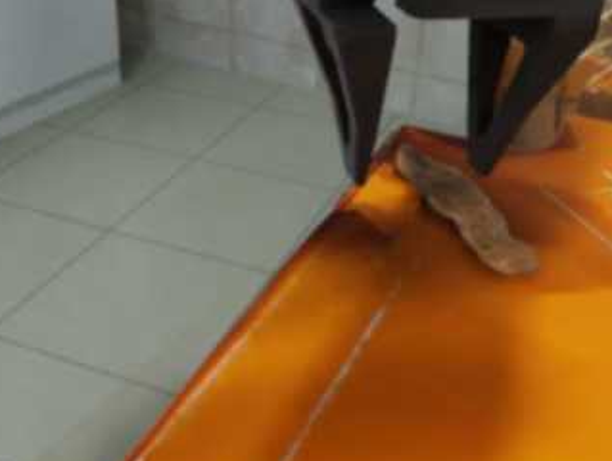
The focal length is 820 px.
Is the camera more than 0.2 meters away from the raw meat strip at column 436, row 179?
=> Yes
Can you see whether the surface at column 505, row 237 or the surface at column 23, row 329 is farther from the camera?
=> The surface at column 23, row 329
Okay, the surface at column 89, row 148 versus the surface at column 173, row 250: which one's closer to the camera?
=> The surface at column 173, row 250
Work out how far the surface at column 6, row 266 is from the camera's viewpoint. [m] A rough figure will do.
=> 1.6 meters
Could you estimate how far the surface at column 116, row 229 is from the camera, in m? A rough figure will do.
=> 1.7 meters
